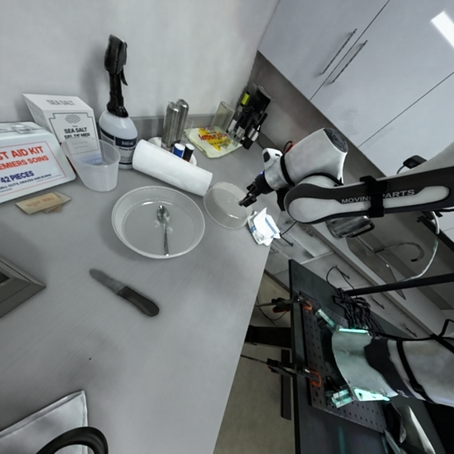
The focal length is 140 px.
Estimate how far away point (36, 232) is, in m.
0.31
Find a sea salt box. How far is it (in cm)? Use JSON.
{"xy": [56, 115], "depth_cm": 31.0}
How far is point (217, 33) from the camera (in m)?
0.59
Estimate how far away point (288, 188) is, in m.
0.46
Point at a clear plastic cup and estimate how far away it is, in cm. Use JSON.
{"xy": [97, 154], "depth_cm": 41.5}
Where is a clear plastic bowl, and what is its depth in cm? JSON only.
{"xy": [145, 231], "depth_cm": 43.2}
